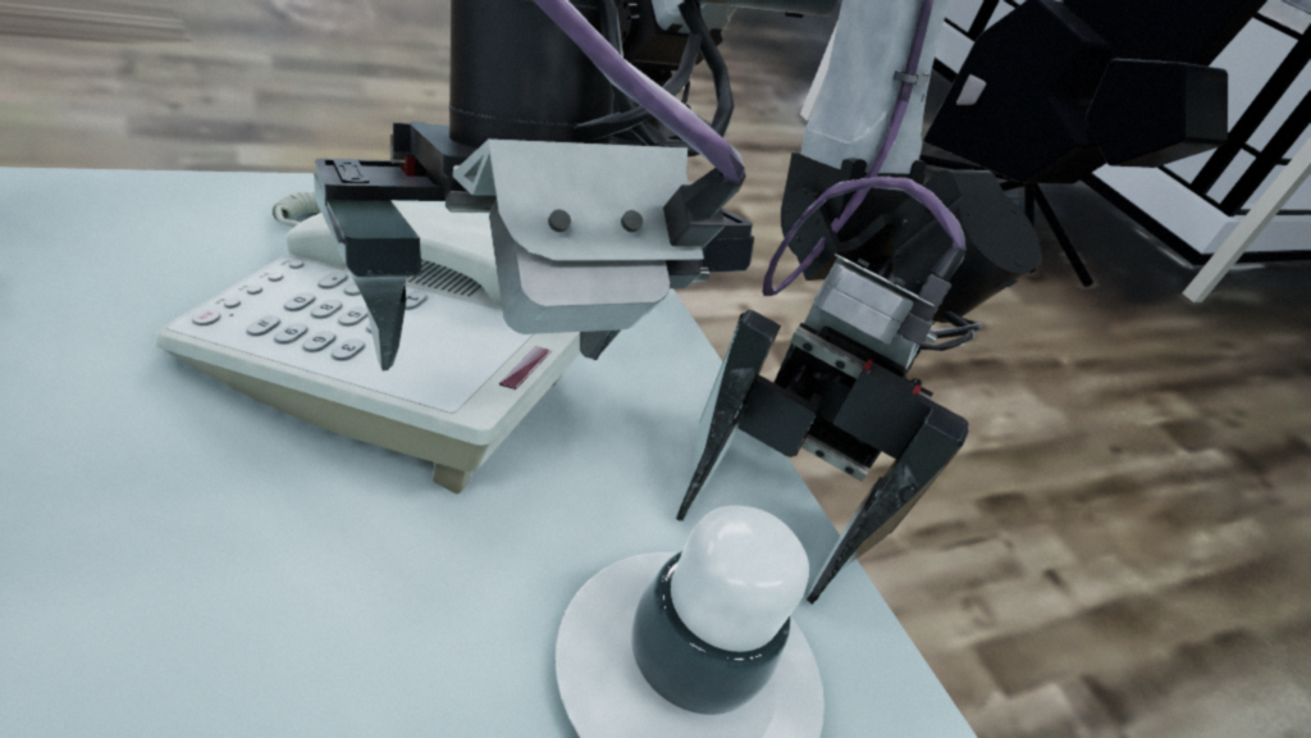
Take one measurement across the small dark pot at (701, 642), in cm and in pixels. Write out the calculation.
Actual size ≈ 6.9 cm
Endpoints: (639, 603), (767, 684)
Size in the image = √((767 - 639)² + (684 - 603)²) = 151 px
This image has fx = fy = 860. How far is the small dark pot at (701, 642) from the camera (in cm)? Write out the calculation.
Depth = focal length · actual size / size in the image = 860 · 6.9 / 151 = 39.3 cm
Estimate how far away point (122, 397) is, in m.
0.454
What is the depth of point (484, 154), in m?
0.227
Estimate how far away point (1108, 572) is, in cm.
170.3
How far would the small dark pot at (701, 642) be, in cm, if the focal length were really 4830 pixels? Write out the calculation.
Depth = focal length · actual size / size in the image = 4830 · 6.9 / 151 = 220.7 cm
